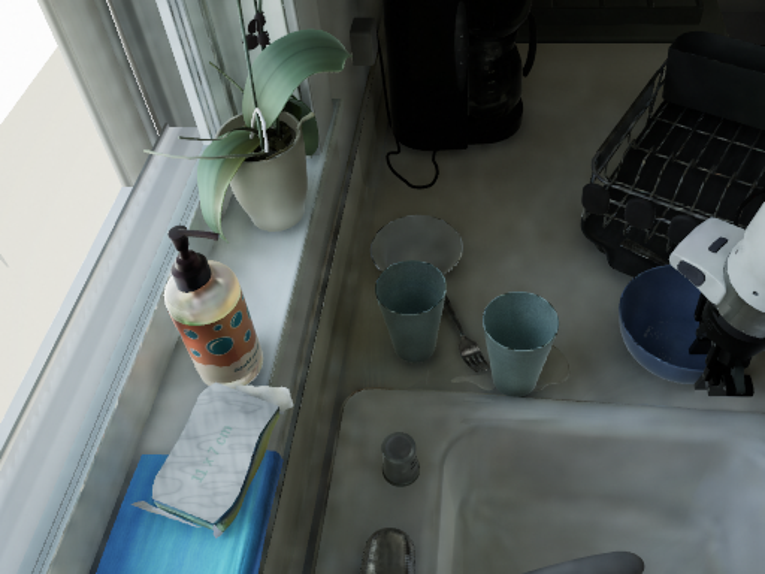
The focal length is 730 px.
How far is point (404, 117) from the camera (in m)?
1.235
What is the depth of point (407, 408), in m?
0.926
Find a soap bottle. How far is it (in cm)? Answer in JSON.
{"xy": [206, 322], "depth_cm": 58.5}
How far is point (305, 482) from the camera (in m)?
0.884
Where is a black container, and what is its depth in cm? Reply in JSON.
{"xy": [697, 69], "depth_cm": 114.3}
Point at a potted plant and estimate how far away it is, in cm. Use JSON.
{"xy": [275, 127], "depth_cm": 73.8}
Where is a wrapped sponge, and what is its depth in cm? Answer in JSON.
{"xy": [199, 471], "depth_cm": 59.2}
